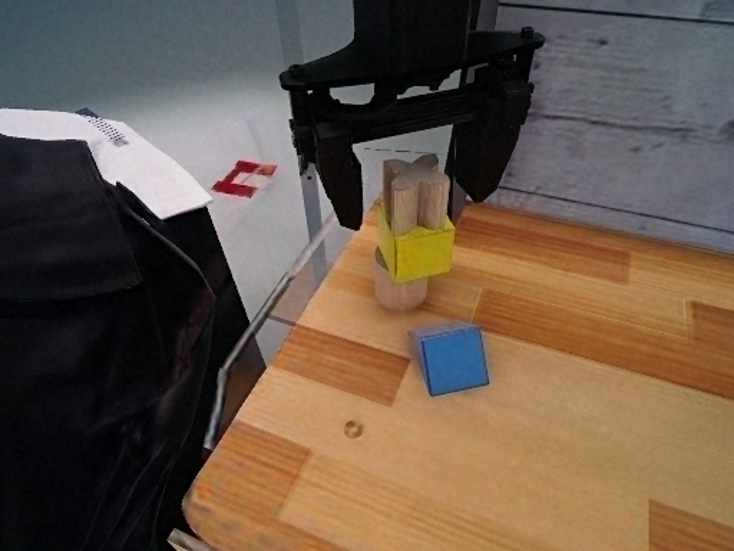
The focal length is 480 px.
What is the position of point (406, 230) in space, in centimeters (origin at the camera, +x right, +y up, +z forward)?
(1.7, 2.0, 21.2)

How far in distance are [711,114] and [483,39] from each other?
0.140 meters

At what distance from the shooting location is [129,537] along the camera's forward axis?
33.8 cm

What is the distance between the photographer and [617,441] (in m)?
0.205

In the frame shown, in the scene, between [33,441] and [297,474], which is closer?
[297,474]

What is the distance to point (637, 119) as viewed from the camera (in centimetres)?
25.3

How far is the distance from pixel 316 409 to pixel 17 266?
0.729ft

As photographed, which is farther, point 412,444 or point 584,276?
point 584,276

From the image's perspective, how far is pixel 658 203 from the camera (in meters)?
0.279

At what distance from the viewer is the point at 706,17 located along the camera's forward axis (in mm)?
214

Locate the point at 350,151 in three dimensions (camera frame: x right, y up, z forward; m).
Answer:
(-0.006, 0.047, 0.182)

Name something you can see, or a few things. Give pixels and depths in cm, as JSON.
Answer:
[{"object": "beige cross-shaped block", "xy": [412, 195], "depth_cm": 20.1}, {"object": "beige round block", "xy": [394, 293], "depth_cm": 24.9}, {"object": "yellow cube", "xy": [416, 248], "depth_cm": 21.9}, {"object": "blue triangular block", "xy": [458, 353], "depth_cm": 22.3}]

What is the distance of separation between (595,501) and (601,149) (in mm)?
185

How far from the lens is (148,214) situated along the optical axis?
0.388 m

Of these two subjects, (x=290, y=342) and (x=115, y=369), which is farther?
(x=115, y=369)

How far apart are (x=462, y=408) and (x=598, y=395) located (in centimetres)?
6.3

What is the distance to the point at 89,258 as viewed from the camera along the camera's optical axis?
0.304 metres

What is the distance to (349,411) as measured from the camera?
0.717 feet
